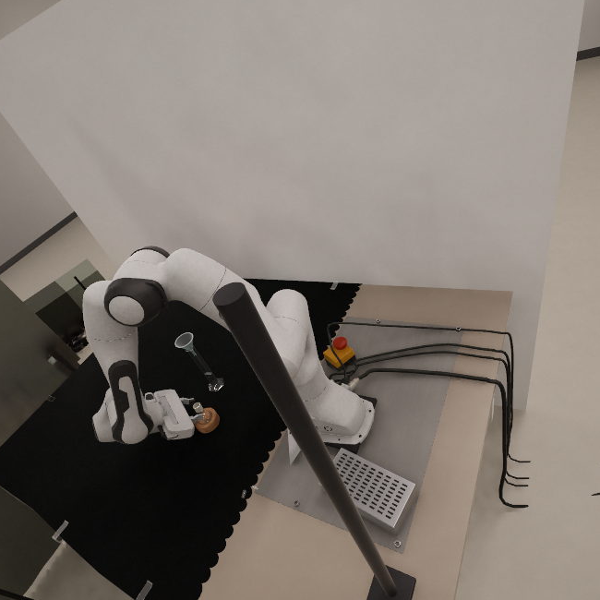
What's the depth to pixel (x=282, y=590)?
Roughly 80.1 cm.

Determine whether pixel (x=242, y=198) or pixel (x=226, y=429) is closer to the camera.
Pixel (x=226, y=429).

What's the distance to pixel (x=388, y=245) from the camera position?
Roughly 138.2 cm.

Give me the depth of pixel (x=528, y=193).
Roughly 108.4 cm.

